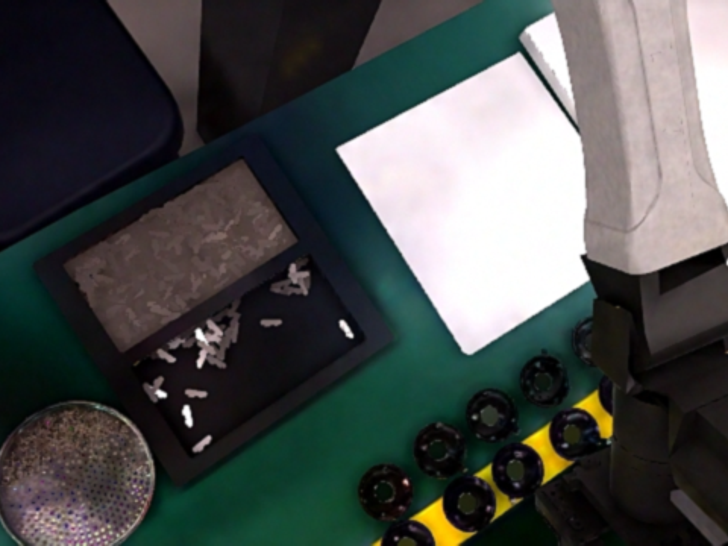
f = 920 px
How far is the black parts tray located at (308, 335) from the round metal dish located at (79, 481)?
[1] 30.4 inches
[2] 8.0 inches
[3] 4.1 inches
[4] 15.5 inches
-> 2
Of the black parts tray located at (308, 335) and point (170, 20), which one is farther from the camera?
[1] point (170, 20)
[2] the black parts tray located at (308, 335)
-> 1
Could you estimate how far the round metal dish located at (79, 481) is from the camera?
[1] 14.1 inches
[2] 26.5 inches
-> 2
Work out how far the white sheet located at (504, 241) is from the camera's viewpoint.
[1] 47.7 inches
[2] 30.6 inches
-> 2
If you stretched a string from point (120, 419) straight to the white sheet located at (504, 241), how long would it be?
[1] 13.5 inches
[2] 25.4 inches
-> 1
